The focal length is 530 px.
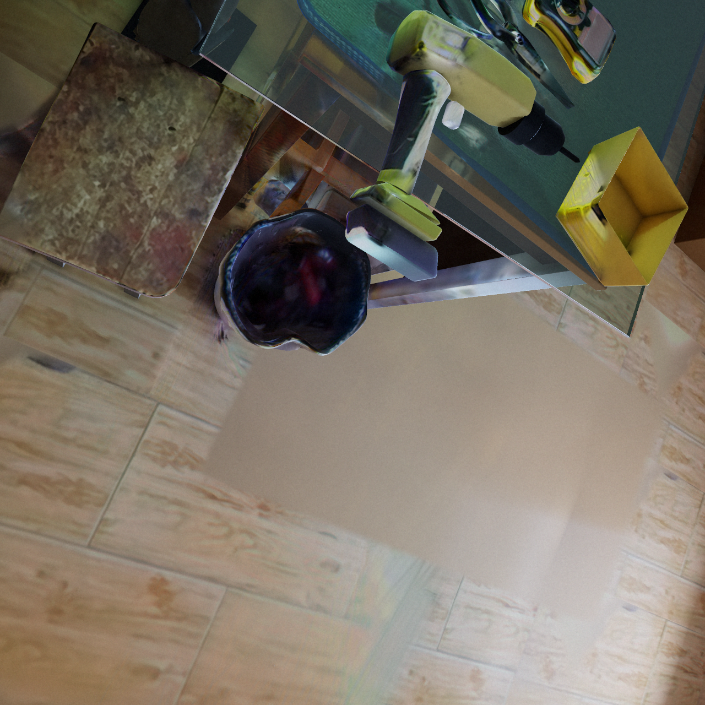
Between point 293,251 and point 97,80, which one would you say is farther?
point 293,251

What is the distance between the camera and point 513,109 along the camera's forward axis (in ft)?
1.707

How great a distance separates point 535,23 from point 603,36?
0.090 metres

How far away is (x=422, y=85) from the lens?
488 millimetres

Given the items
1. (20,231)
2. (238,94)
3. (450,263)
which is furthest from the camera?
(450,263)

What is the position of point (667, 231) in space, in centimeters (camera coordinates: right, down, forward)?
(36.7, -14.1, 61.6)

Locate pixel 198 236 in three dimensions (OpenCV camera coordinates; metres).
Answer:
(-0.214, -0.161, 0.737)

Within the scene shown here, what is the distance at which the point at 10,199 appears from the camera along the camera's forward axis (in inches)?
25.09

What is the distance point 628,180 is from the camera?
2.079ft

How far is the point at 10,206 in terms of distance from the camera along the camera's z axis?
25.09 inches

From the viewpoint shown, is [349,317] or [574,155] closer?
[574,155]

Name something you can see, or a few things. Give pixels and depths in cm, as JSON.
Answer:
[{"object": "yellow box", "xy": [613, 196], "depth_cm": 63.7}, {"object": "metal scissors", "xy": [543, 73], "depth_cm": 58.5}, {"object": "wooden stool", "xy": [112, 178], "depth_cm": 68.8}, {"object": "waste bin", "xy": [299, 264], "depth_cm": 110.6}, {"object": "yellow multimeter", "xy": [589, 28], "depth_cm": 59.9}, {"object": "yellow-green cordless drill", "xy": [396, 230], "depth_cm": 50.2}]

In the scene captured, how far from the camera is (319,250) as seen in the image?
1044 mm

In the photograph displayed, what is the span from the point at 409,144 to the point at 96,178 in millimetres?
427

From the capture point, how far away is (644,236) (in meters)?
0.640

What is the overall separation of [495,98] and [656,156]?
21.7cm

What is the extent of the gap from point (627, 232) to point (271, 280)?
0.708 meters

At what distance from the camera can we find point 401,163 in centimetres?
48.9
